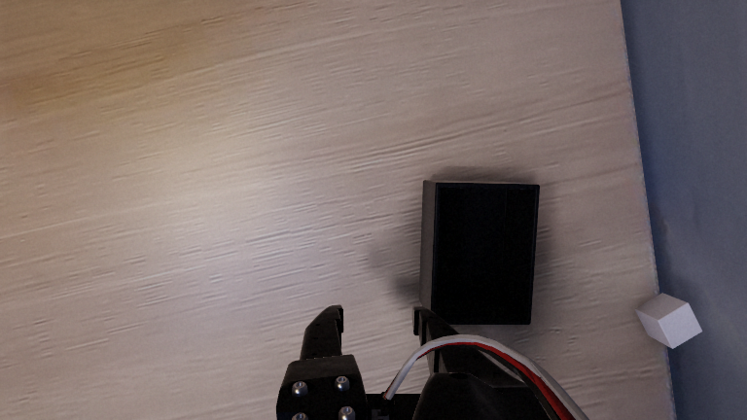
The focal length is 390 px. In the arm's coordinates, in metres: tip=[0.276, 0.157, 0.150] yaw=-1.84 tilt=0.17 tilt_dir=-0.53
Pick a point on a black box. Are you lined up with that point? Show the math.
Black box: pixel (471, 262)
Spot straight below the gripper: (370, 275)
Gap right in the image ≈ 0.058 m
Gap up in the image ≈ 0.008 m
Image right, in the arm's axes = (cos(yaw), sin(yaw)) = (cos(-1.84), sin(-1.84)) = (-0.266, -0.964)
Image up, in the arm's axes = (-sin(yaw), cos(yaw)) = (0.964, -0.266)
Move = gap right × image right + gap up × image up = 0.058 × (-0.266, -0.964) + 0.008 × (0.964, -0.266) = (-0.008, -0.058) m
Goal = tip + move = (0.276, 0.157) + (-0.008, -0.058) = (0.268, 0.099) m
Distance to move = √((-0.008)² + (-0.058)²) = 0.059 m
Lined up (within 0.02 m)? 0.059 ≥ 0.02, so no
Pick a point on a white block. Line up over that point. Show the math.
White block: pixel (665, 323)
Spot straight below the gripper: (370, 275)
Gap right in the image ≈ 0.162 m
Gap up in the image ≈ -0.025 m
Image right, in the arm's axes = (cos(yaw), sin(yaw)) = (cos(-1.84), sin(-1.84)) = (-0.266, -0.964)
Image up, in the arm's axes = (-sin(yaw), cos(yaw)) = (0.964, -0.266)
Move = gap right × image right + gap up × image up = 0.162 × (-0.266, -0.964) + (-0.025) × (0.964, -0.266) = (-0.067, -0.150) m
Goal = tip + move = (0.276, 0.157) + (-0.067, -0.150) = (0.209, 0.007) m
Distance to move = √((-0.067)² + (-0.150)²) = 0.164 m
Lined up to begin with (within 0.02 m)? 0.164 ≥ 0.02, so no
